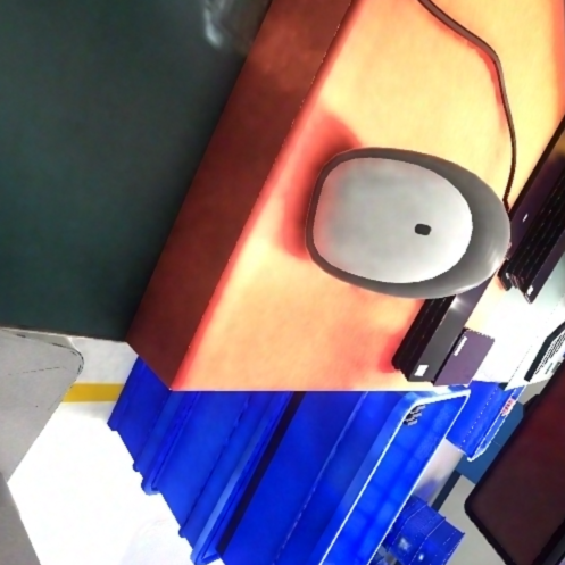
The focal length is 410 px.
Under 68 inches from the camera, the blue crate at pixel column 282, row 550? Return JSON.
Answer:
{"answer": true}
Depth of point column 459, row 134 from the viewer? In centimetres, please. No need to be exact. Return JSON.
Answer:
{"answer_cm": 30}
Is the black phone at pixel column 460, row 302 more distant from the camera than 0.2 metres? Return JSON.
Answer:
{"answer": true}
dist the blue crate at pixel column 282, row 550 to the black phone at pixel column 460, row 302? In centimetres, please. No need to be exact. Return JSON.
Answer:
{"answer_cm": 71}
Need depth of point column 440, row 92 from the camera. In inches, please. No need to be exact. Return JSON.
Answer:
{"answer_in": 10}
